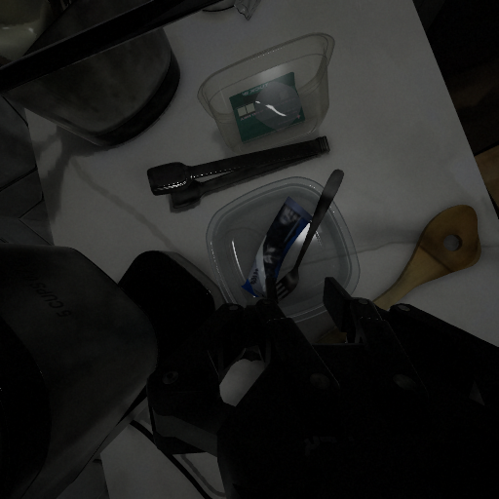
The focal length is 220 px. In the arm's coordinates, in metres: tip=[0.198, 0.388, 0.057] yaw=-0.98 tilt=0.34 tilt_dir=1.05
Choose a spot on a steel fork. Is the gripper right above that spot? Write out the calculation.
Steel fork: at (335, 180)
Going straight down, the gripper lands at: (294, 274)
Offset right in the picture ~ 0.044 m
Offset up in the picture ~ 0.108 m
Picture right, in the arm's axes = (cos(yaw), sin(yaw)) = (cos(-0.98), sin(-0.98)) = (0.557, -0.830)
Picture up, in the arm's axes = (-sin(yaw), cos(yaw)) = (0.830, 0.557)
Move = offset right * picture right + offset up * picture up = 0.044 * (0.557, -0.830) + 0.108 * (0.830, 0.557) = (0.114, 0.024) m
Goal = tip + move = (0.198, 0.388) + (0.114, 0.024) = (0.312, 0.412) m
Length of the move = sqrt(0.114**2 + 0.024**2) = 0.116 m
Lined up (within 0.02 m)? 0.116 >= 0.02, so no
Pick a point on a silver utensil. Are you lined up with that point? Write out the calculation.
Silver utensil: at (173, 182)
Going straight down, the gripper lands at: (294, 274)
Offset right in the picture ~ -0.146 m
Offset up in the picture ~ 0.114 m
Picture right, in the arm's axes = (cos(yaw), sin(yaw)) = (cos(-0.98), sin(-0.98)) = (0.557, -0.830)
Picture up, in the arm's axes = (-sin(yaw), cos(yaw)) = (0.830, 0.557)
Move = offset right * picture right + offset up * picture up = -0.146 * (0.557, -0.830) + 0.114 * (0.830, 0.557) = (0.013, 0.185) m
Goal = tip + move = (0.198, 0.388) + (0.013, 0.185) = (0.211, 0.573) m
Length of the move = sqrt(0.013**2 + 0.185**2) = 0.185 m
Lined up (within 0.02 m)? 0.185 >= 0.02, so no
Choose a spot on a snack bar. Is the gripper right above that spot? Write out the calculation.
Snack bar: at (282, 234)
Going straight down, the gripper lands at: (294, 274)
Offset right in the picture ~ -0.017 m
Offset up in the picture ~ 0.054 m
Picture right, in the arm's axes = (cos(yaw), sin(yaw)) = (cos(-0.98), sin(-0.98)) = (0.557, -0.830)
Picture up, in the arm's axes = (-sin(yaw), cos(yaw)) = (0.830, 0.557)
Move = offset right * picture right + offset up * picture up = -0.017 * (0.557, -0.830) + 0.054 * (0.830, 0.557) = (0.035, 0.044) m
Goal = tip + move = (0.198, 0.388) + (0.035, 0.044) = (0.233, 0.432) m
Length of the move = sqrt(0.035**2 + 0.044**2) = 0.056 m
Lined up (within 0.02 m)? 0.056 >= 0.02, so no
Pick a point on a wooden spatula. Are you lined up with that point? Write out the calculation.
Wooden spatula: at (427, 262)
Going straight down, the gripper lands at: (294, 274)
Offset right in the picture ~ 0.160 m
Offset up in the picture ~ 0.016 m
Picture right, in the arm's axes = (cos(yaw), sin(yaw)) = (cos(-0.98), sin(-0.98)) = (0.557, -0.830)
Picture up, in the arm's axes = (-sin(yaw), cos(yaw)) = (0.830, 0.557)
Move = offset right * picture right + offset up * picture up = 0.160 * (0.557, -0.830) + 0.016 * (0.830, 0.557) = (0.102, -0.124) m
Goal = tip + move = (0.198, 0.388) + (0.102, -0.124) = (0.300, 0.264) m
Length of the move = sqrt(0.102**2 + (-0.124)**2) = 0.161 m
Lined up (within 0.02 m)? 0.161 >= 0.02, so no
